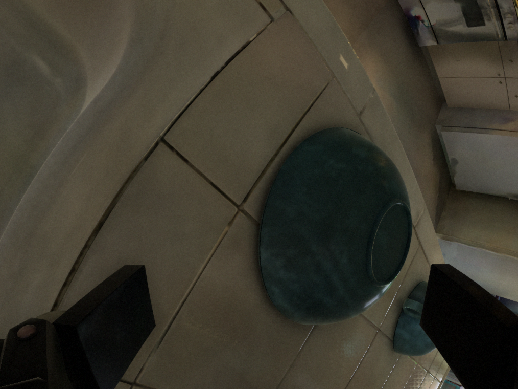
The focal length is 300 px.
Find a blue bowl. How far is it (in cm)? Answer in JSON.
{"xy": [350, 244], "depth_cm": 16.1}
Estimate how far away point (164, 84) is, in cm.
11.6
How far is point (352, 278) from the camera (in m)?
0.168
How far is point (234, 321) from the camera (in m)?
0.172
